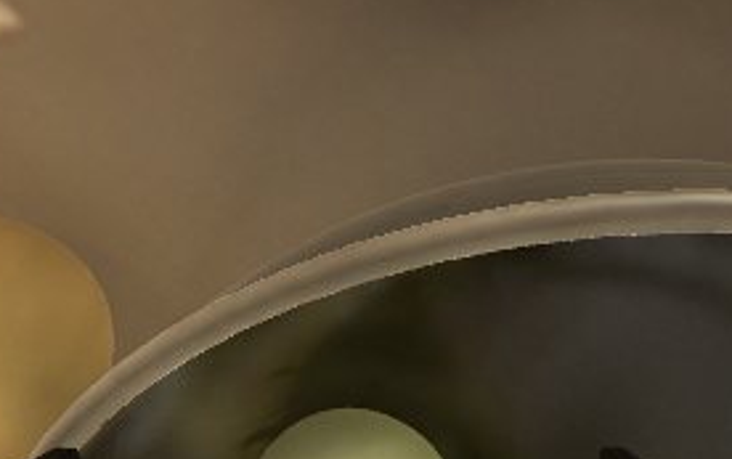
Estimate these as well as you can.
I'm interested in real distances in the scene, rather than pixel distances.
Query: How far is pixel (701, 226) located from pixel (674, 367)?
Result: 12.6 cm
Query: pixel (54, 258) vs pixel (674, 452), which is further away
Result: Pixel (674, 452)
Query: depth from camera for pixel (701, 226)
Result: 11.0 cm
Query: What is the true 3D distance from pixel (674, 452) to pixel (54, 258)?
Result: 17.8 cm
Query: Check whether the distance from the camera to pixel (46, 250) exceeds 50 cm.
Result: No
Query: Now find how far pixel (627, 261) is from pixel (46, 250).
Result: 14.0 cm
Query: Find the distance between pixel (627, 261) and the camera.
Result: 20.6 cm
